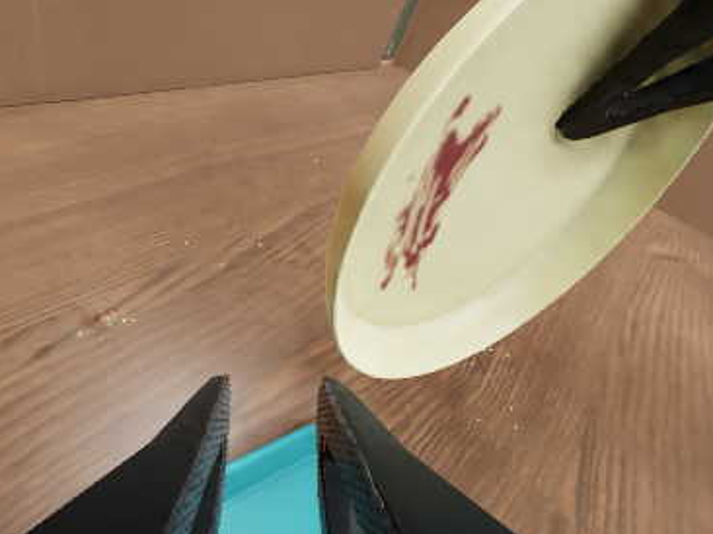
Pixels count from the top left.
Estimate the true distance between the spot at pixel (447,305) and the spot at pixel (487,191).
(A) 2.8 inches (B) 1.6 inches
(A)

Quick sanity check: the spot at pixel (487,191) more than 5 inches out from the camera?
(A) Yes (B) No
(A)

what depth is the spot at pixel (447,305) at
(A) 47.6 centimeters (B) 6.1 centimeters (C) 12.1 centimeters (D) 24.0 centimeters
(D)

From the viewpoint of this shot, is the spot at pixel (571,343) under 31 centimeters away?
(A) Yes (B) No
(B)

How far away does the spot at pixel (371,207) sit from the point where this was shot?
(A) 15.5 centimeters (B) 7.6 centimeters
(A)

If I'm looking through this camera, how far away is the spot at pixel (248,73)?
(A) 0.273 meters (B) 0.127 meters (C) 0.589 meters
(C)

